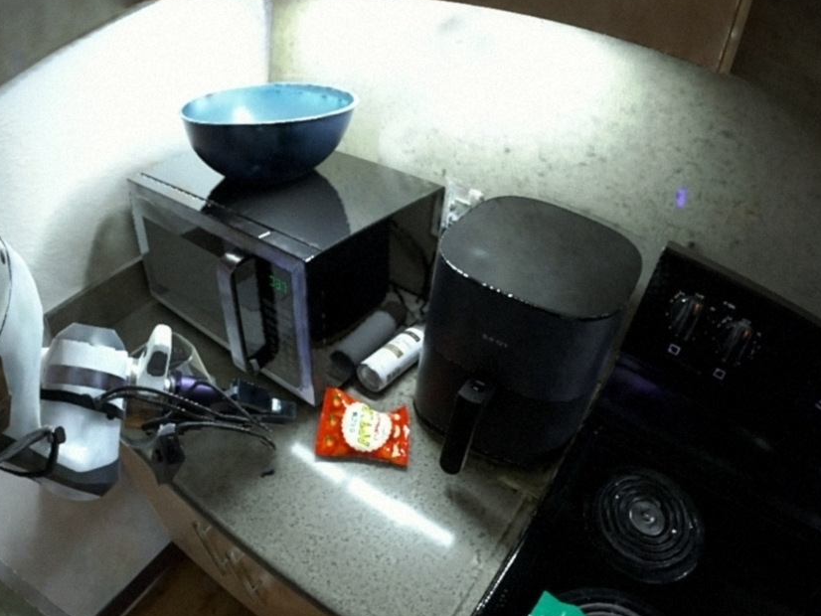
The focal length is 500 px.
> Between the red packet at pixel (377, 437) and the blue bowl at pixel (291, 117), what's the distance, in m? No need to be exact. Return JSON.
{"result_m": 0.60}
> How wide is the black air fryer, in m? No need to be exact. Return JSON.
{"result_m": 0.24}
> Do you think the blue bowl or the black air fryer is closer to the camera? Return JSON.
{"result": "black air fryer"}
> longest dimension the black air fryer
(in m) No need to be exact. Return JSON.
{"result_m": 0.42}
